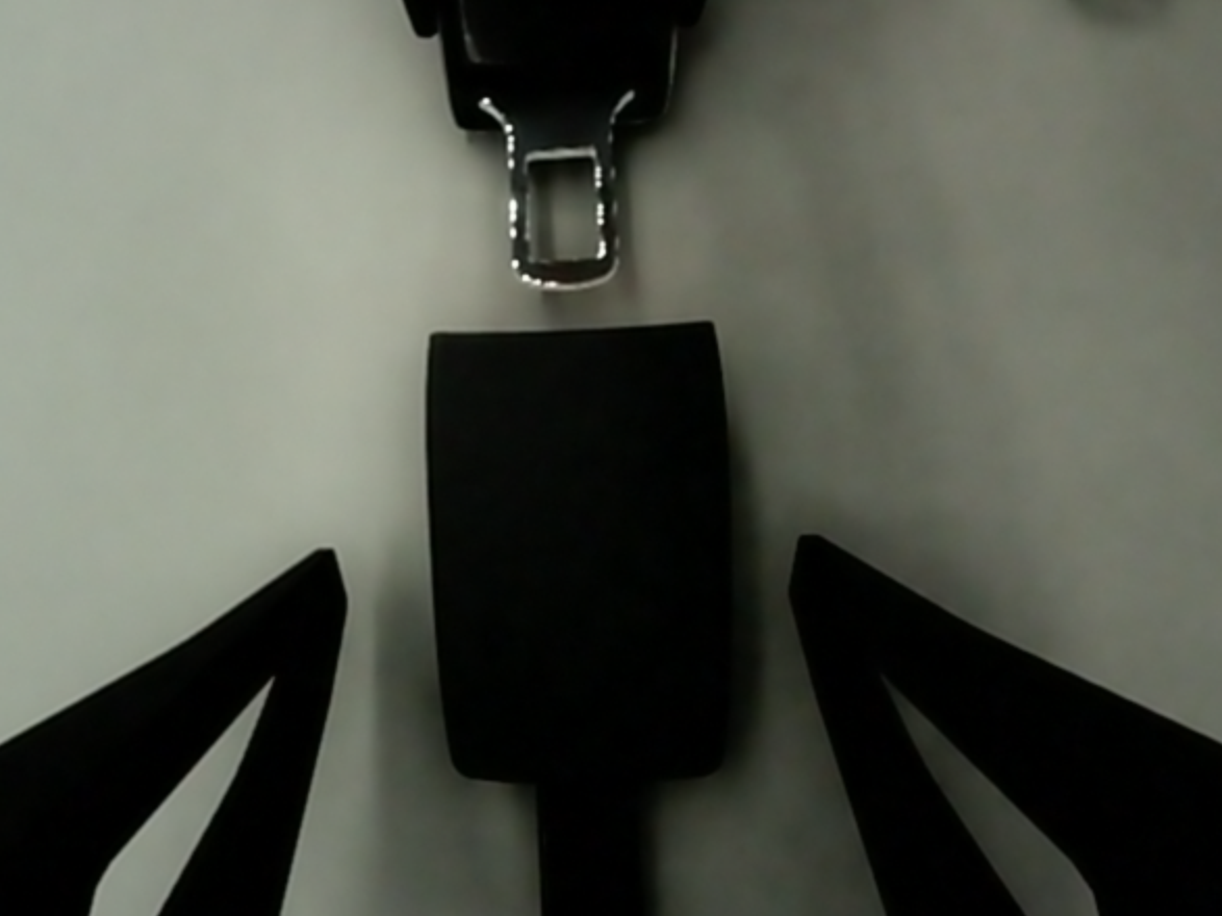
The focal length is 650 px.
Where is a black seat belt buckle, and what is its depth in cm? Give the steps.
Position in the image: (575, 690)
Edge pixels: (445, 729), (728, 717)
Size in the image = √((728 − 445)² + (729 − 717)²) = 283 px
Actual size ≈ 4.5 cm
Depth = focal length × actual size / size in the image = 650 × 4.5 / 283 = 10.3 cm
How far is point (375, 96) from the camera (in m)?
0.16
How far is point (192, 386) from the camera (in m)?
0.14
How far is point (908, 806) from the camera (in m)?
0.09
